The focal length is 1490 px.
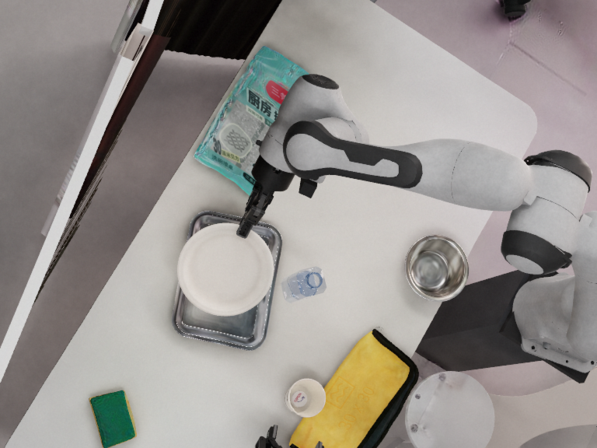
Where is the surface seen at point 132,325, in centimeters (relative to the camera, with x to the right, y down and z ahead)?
(-32.2, 19.7, 288.8)

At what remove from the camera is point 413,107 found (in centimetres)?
308.3

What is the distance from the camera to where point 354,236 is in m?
3.015

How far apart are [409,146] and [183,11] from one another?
3.443ft

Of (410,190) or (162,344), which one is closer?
(410,190)

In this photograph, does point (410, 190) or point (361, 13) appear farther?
point (361, 13)

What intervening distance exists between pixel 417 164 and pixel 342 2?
71.7 cm

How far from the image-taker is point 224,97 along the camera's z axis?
2994 mm

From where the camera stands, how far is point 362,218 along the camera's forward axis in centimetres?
302.4

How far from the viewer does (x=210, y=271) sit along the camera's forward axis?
2817mm

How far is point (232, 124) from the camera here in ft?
9.738

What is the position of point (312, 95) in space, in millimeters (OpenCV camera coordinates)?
(24, -226, 2615)

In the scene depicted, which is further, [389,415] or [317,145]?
[389,415]

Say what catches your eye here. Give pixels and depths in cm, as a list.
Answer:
- plastic bottle (292, 285): 286.3 cm
- white plate (242, 271): 282.1 cm
- steel bowl (426, 263): 304.1 cm
- white paper cup (319, 397): 288.8 cm

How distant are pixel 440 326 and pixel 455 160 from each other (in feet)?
3.499

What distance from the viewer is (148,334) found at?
9.490 feet

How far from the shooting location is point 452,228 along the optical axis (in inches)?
120.69

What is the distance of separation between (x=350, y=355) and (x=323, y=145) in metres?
0.592
